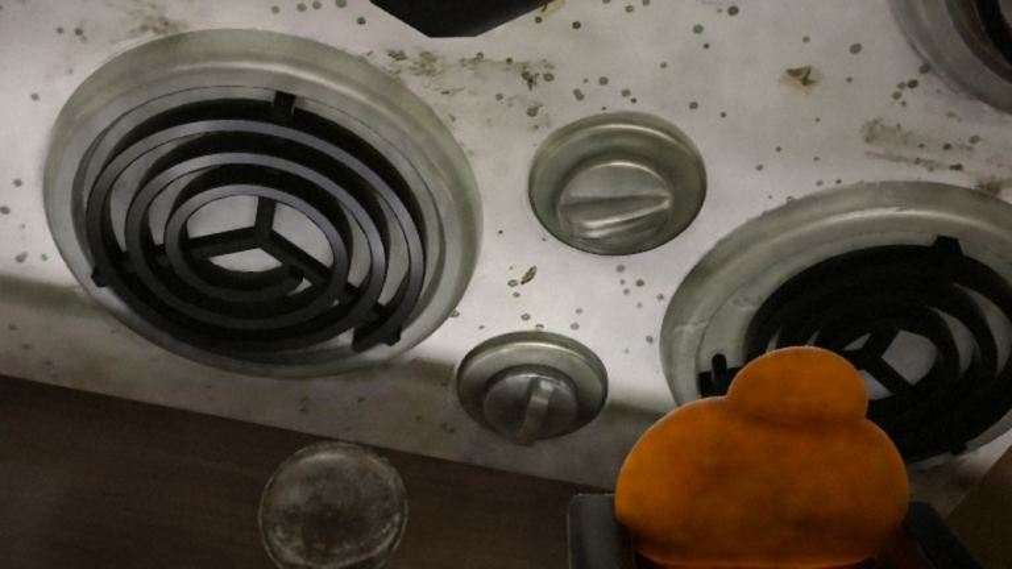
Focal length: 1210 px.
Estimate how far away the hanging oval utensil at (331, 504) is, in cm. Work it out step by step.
Actual size: about 4.4 cm
Endpoints: (259, 504), (407, 504)
Size in the image = 407 - 259 = 148 px
Depth = focal length * actual size / size in the image = 1210 * 4.4 / 148 = 36.0 cm
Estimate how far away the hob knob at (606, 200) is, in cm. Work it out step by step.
Actual size: about 3.4 cm
Endpoints: (556, 200), (673, 200)
Size in the image = 673 - 556 = 117 px
Depth = focal length * actual size / size in the image = 1210 * 3.4 / 117 = 35.2 cm
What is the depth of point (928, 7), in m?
0.310
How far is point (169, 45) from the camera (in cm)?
33.5
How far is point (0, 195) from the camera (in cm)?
38.0
